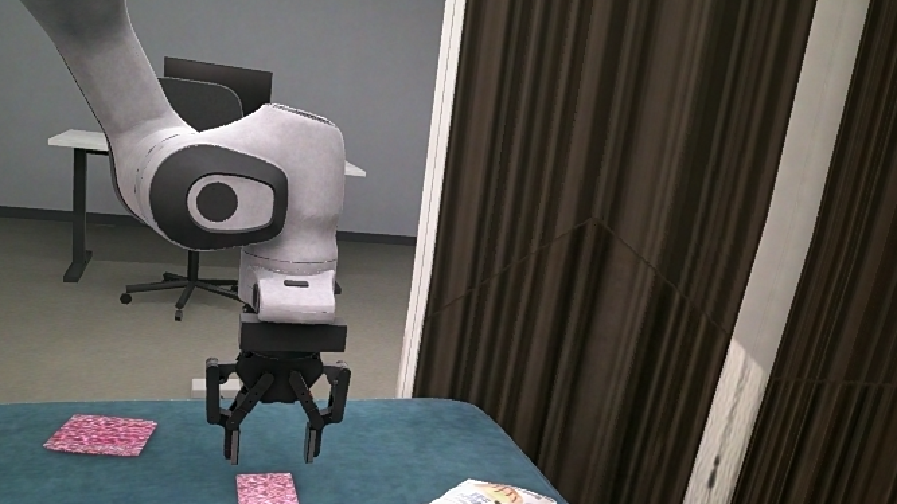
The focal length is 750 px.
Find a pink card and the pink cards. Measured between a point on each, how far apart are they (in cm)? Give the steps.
Pink card: pixel (279, 497), depth ≈ 76.0 cm
Pink cards: pixel (110, 432), depth ≈ 84.9 cm
Difference across the image ≈ 21.7 cm
Depth difference = 84.9 - 76.0 = 8.9 cm
Straight-line distance = √(difference across the image² + depth difference²) = √(21.7² + 8.9²) = 23.5 cm
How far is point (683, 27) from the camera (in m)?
0.996
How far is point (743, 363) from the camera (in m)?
1.074
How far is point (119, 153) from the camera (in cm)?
67.3
